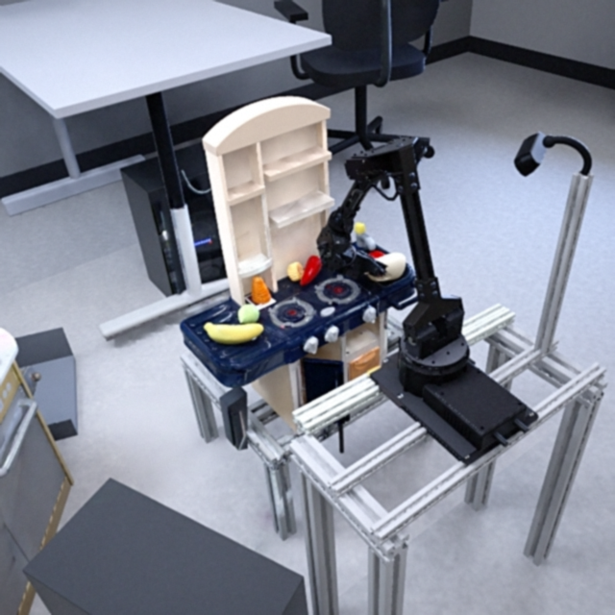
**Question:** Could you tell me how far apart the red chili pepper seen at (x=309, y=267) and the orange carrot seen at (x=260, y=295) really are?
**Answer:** 12.1 centimetres

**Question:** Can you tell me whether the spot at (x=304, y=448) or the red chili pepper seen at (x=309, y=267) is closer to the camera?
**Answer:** the spot at (x=304, y=448)

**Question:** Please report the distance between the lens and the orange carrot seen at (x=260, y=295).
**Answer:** 117.2 centimetres

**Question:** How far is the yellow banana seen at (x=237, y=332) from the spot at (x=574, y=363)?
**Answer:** 56.8 centimetres

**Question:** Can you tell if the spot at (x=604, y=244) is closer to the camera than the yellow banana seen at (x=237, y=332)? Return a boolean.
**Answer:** false

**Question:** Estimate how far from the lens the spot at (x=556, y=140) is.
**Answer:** 80.7 centimetres

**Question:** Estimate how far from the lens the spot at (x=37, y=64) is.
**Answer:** 169.5 centimetres

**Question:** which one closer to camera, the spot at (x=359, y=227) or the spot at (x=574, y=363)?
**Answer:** the spot at (x=574, y=363)

